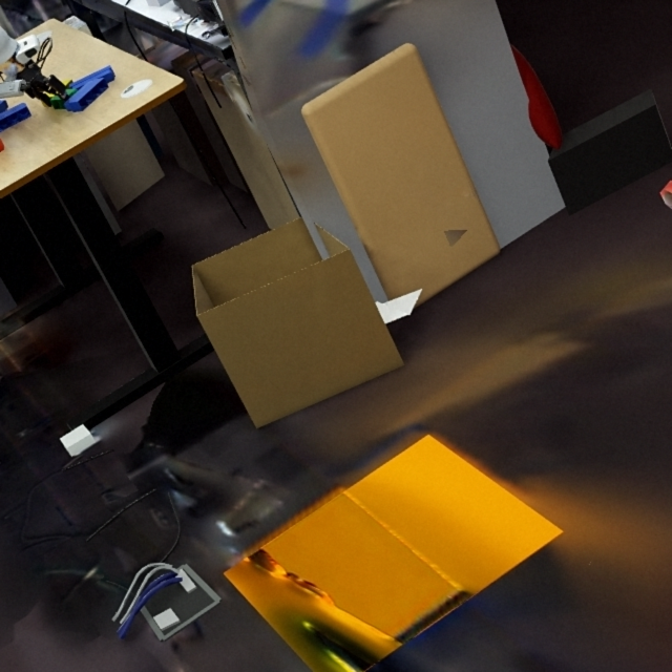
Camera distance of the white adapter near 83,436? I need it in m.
Around 4.83 metres.
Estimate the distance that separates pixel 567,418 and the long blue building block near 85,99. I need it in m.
Around 1.64 metres.
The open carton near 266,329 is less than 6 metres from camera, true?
Yes.
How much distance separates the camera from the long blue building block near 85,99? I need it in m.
Around 4.73 metres.
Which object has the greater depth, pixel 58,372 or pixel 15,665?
Pixel 58,372.
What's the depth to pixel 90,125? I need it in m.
Around 4.60 metres.
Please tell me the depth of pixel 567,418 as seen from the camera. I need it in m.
Around 4.01 metres.
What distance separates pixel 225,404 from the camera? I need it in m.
Around 4.72 metres.
